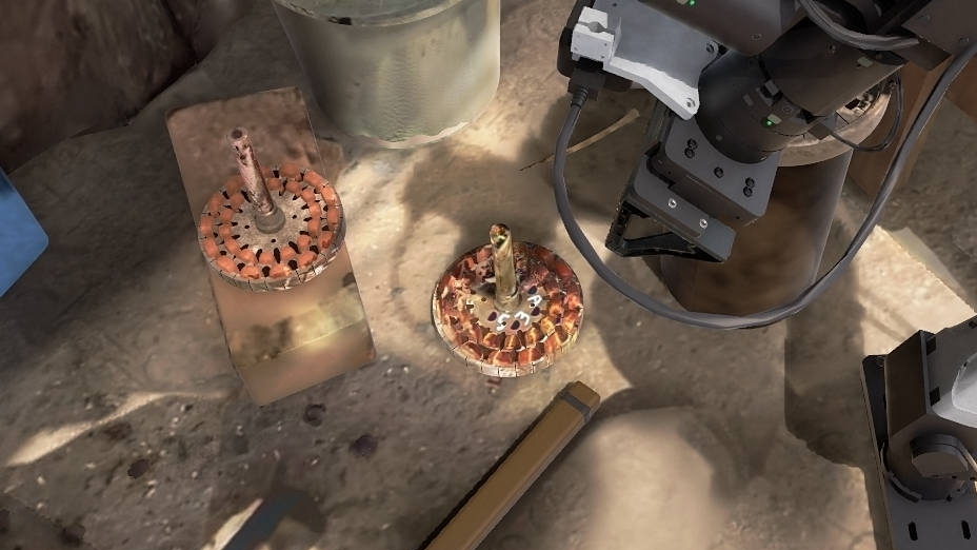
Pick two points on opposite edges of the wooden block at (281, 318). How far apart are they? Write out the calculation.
True size ≈ 11.4 cm
Edge pixels: (225, 335), (361, 296)
Size in the image = sqrt((361 - 225)^2 + (335 - 296)^2) = 141 px
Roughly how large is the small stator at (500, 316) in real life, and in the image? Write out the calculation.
True size ≈ 13.5 cm
Edge pixels: (456, 360), (560, 257)
Size in the image = sqrt((560 - 456)^2 + (360 - 257)^2) = 146 px
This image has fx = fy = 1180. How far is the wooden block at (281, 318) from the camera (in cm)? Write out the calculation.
Distance = focal length * true size / size in the image = 1180 * 11.4 / 141 = 95.4 cm
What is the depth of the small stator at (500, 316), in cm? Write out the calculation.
Distance = focal length * true size / size in the image = 1180 * 13.5 / 146 = 109.1 cm
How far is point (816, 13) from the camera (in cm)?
49.8
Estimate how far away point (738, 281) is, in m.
0.969
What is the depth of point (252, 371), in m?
0.955
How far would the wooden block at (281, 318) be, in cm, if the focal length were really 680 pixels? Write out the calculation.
Distance = focal length * true size / size in the image = 680 * 11.4 / 141 = 55.0 cm
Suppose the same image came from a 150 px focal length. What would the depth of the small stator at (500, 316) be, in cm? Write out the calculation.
Distance = focal length * true size / size in the image = 150 * 13.5 / 146 = 13.9 cm
